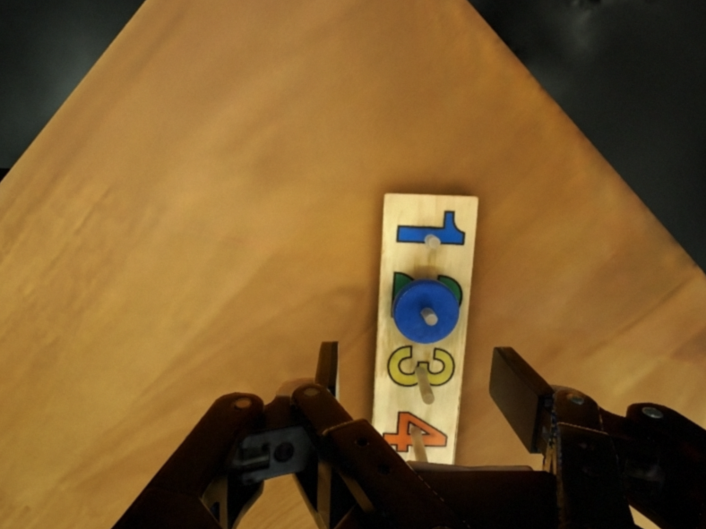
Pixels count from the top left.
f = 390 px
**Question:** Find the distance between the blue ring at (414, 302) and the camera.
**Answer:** 22.4 cm

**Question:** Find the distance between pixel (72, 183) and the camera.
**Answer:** 23.1 cm

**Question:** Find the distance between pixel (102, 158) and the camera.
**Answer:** 22.9 cm

